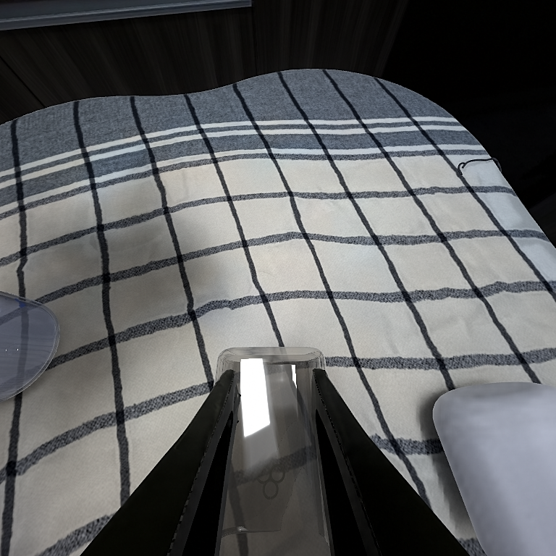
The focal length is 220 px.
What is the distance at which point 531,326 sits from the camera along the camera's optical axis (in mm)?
169

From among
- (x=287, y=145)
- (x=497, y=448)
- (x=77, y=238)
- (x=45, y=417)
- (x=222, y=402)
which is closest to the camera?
(x=222, y=402)

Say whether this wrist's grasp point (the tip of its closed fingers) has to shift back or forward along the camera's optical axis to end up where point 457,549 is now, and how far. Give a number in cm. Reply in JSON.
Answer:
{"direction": "back", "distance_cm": 5.7}

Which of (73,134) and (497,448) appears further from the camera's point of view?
(73,134)

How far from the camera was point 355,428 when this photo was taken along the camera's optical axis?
62 millimetres

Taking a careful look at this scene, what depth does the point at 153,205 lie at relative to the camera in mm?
211

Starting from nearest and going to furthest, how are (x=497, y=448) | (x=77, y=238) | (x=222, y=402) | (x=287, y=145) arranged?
(x=222, y=402)
(x=497, y=448)
(x=77, y=238)
(x=287, y=145)

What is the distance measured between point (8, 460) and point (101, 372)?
6.2cm

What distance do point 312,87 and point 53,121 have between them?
1.005 ft

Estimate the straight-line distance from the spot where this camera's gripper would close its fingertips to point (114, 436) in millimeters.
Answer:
127

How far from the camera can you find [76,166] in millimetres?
227

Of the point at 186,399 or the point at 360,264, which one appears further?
the point at 360,264

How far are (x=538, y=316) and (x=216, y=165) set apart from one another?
12.24 inches

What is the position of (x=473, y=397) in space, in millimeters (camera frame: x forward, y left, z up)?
(114, -102, -62)

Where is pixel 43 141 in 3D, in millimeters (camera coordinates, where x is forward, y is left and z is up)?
(238, 255, 148)

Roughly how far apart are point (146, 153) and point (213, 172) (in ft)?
0.257

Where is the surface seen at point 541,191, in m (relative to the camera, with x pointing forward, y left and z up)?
(0.395, -0.473, 0.155)

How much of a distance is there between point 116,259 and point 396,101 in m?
0.356

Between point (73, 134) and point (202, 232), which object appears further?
point (73, 134)

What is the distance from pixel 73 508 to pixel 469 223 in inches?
14.09

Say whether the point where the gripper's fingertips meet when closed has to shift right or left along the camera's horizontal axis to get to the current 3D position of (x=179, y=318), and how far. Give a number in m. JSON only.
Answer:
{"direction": "left", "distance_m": 0.074}

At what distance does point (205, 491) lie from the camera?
0.231 ft

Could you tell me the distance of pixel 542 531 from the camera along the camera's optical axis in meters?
0.084

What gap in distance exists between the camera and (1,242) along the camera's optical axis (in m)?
0.191

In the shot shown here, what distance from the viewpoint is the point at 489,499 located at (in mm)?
97

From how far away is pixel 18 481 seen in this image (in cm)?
12.9

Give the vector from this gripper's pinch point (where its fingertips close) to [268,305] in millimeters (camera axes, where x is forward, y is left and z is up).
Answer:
(80, 6, 22)
